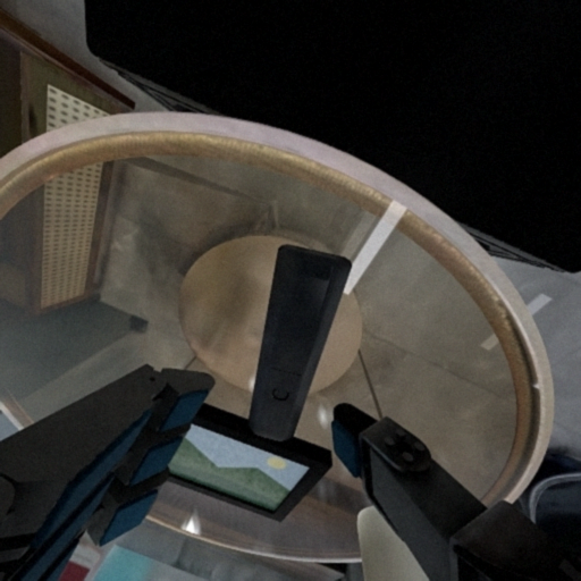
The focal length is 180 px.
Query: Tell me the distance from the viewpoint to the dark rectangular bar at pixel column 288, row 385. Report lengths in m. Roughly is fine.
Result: ~0.13 metres.
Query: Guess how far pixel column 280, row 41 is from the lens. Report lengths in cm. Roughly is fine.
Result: ~15 centimetres.
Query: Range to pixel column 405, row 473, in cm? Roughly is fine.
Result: ~7 centimetres.
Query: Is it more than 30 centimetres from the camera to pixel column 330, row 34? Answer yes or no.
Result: No.
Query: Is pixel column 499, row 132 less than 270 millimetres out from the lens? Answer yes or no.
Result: Yes.
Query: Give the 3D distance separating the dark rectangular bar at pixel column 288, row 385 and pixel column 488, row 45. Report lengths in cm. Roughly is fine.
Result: ~29 centimetres.
